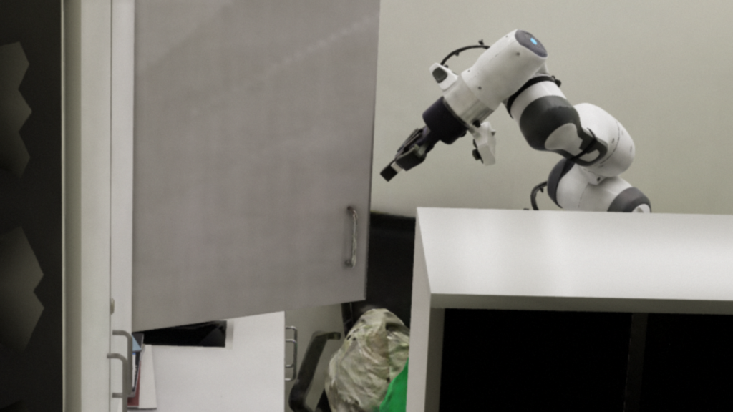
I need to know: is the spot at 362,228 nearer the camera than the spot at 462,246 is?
No
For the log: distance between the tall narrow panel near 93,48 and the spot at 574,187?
1.54 metres
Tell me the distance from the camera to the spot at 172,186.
3.49 metres
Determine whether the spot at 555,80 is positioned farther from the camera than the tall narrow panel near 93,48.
Yes
